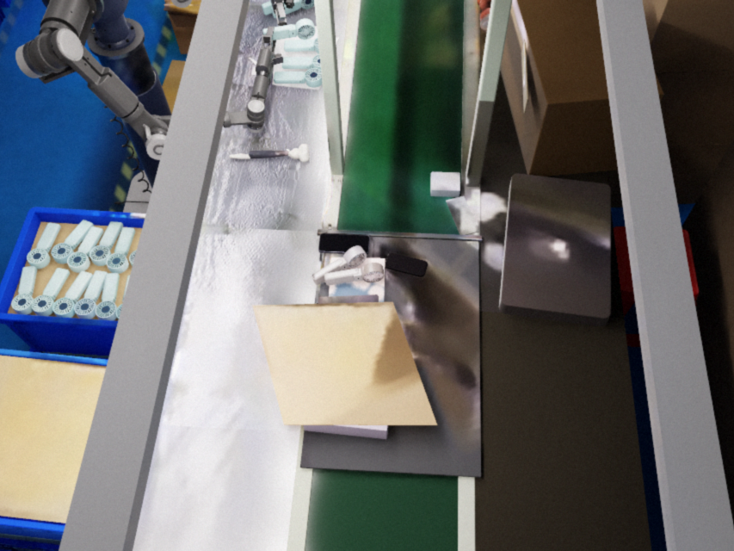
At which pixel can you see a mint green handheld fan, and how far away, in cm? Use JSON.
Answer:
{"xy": [305, 26], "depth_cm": 263.5}

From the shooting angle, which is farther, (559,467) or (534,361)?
(534,361)

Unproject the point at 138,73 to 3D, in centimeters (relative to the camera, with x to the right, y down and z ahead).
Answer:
(-78.2, -69.2, 264.1)

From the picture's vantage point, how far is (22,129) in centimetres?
366.7

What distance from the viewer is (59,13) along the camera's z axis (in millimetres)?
2140

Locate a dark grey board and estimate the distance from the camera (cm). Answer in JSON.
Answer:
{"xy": [430, 313], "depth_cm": 225.8}

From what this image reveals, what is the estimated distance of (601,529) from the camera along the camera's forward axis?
1.94 meters

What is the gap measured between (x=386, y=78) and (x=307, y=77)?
0.939 ft

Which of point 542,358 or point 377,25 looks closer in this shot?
point 542,358

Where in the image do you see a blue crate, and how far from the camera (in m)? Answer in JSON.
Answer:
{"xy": [34, 337], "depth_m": 2.610}

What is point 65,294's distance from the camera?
251.2cm

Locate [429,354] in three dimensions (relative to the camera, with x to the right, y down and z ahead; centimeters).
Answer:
(18.1, 22.6, 219.1)

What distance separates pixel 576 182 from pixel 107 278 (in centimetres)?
156.6

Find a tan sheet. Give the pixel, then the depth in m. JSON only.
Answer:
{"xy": [342, 368], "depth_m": 2.099}

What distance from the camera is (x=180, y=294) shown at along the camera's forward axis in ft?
3.80

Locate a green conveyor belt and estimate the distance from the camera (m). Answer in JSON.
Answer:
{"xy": [410, 141], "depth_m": 2.618}

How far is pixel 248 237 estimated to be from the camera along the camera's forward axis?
2426 millimetres

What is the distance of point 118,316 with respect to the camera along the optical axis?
97.66 inches

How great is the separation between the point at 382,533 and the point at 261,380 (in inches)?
21.42

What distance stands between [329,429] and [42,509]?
77.5cm

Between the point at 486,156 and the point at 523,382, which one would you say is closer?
the point at 523,382

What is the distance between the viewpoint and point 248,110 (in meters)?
2.45
